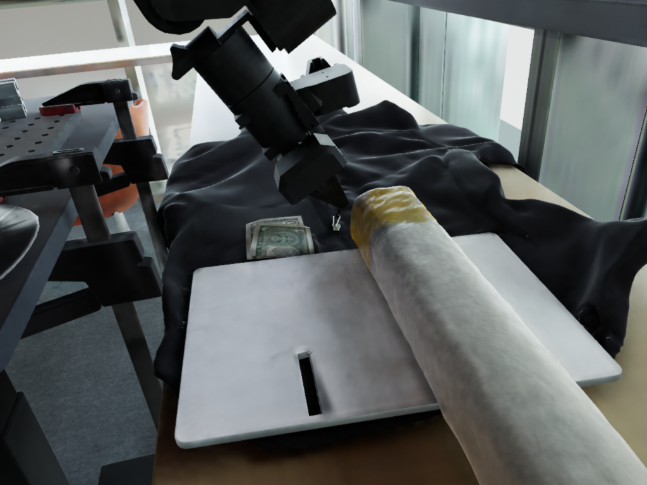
Q1. Tell me by how much the spot at [407, 30] is farther from the camera than the spot at [249, 455]. Use a full sentence.
A1. How much farther the spot at [407, 30] is than the spot at [249, 455] from the camera: 133 cm.

Q2. What distance is there between the spot at [249, 455] and the green banknotes at [270, 232]? Use a full sentence.
A2. The real-world distance between the spot at [249, 455] and the green banknotes at [270, 232] is approximately 24 cm.

Q3. Which one is deeper in the image, the long roll at [495, 358] or the green banknotes at [270, 232]? Use a full sentence.
A3. Measured from the camera, the farther of the green banknotes at [270, 232] and the long roll at [495, 358] is the green banknotes.

Q4. For the log: distance between the long roll at [495, 358] and the spot at [639, 398]? Use a full sentence.
A4. From the long roll at [495, 358] to the spot at [639, 398] it is 15 cm.

Q5. What is the distance between the camera and the spot at [479, 170]? Use a full sentence.
A5. From where the picture was taken, the spot at [479, 170] is about 57 cm away.

Q6. For this image, determine the depth of the spot at [214, 235]. Use a full sentence.
A6. In this image, the depth of the spot at [214, 235] is roughly 53 cm.

Q7. Which has the lower depth value, the spot at [458, 388] or the spot at [144, 226]? Use a full sentence.
A7. Of the spot at [458, 388] and the spot at [144, 226], nearest the camera position is the spot at [458, 388].

